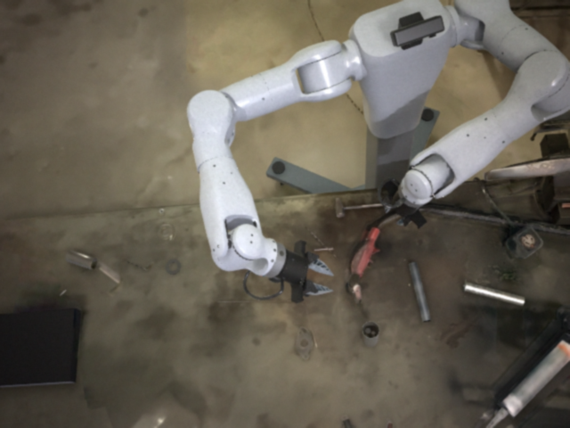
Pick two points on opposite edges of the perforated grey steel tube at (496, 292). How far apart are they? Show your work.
Actual span ≈ 15.5 cm
Opposite edges: (463, 285), (524, 299)
Apparent span = √((524 - 463)² + (299 - 285)²) = 63 px
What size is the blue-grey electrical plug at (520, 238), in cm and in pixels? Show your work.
Actual span ≈ 9.0 cm
Opposite edges: (510, 226), (532, 253)
Apparent span = √((532 - 510)² + (253 - 226)²) = 35 px
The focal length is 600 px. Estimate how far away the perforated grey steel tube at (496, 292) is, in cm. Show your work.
Depth = focal length · actual span / apparent span = 600 · 15.5 / 63 = 147.6 cm
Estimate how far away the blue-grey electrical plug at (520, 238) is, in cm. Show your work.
Depth = focal length · actual span / apparent span = 600 · 9.0 / 35 = 154.3 cm
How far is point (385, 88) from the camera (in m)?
1.447
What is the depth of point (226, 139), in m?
1.323
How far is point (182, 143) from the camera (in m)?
2.820
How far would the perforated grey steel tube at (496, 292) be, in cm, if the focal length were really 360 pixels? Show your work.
Depth = focal length · actual span / apparent span = 360 · 15.5 / 63 = 88.6 cm
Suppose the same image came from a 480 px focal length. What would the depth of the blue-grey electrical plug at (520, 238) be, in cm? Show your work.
Depth = focal length · actual span / apparent span = 480 · 9.0 / 35 = 123.4 cm
